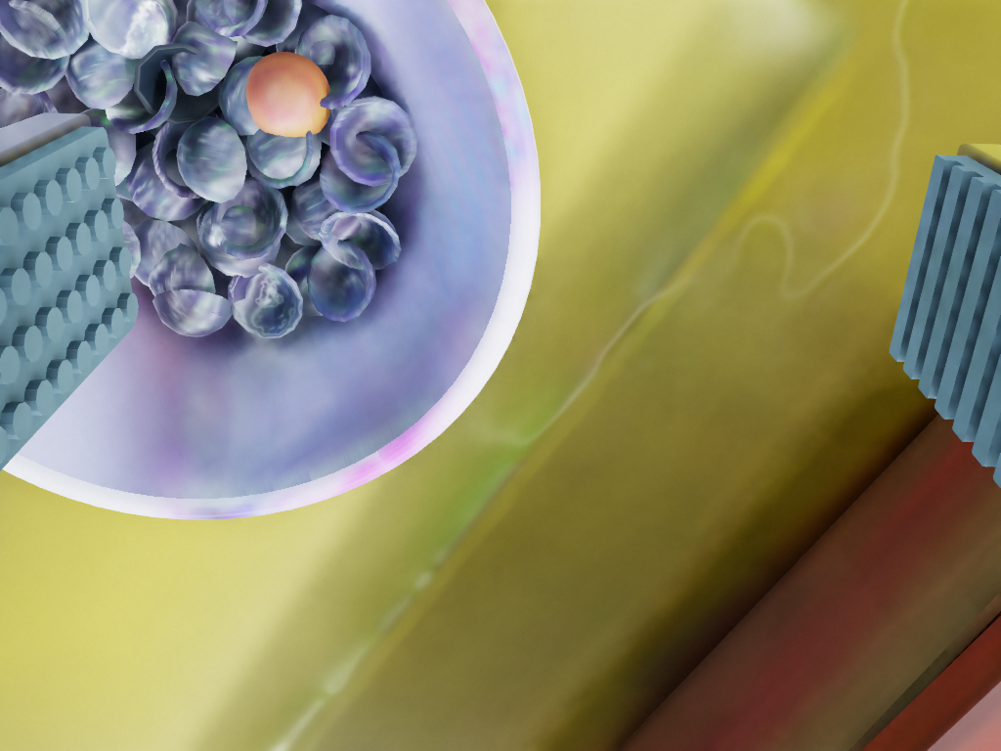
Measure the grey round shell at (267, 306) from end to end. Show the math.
True size ≈ 1.4 cm
Endpoints: (255, 275), (280, 337)
Size in pixels = sqrt((280 - 255)^2 + (337 - 275)^2) = 67 px
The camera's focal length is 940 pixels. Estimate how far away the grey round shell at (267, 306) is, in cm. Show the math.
Distance = focal length * true size / size in pixels = 940 * 1.4 / 67 = 19.6 cm
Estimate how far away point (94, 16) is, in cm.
16.8
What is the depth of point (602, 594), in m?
0.239
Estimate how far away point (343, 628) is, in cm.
24.3
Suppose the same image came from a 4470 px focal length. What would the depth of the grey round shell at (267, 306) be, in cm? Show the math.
Distance = focal length * true size / size in pixels = 4470 * 1.4 / 67 = 93.4 cm
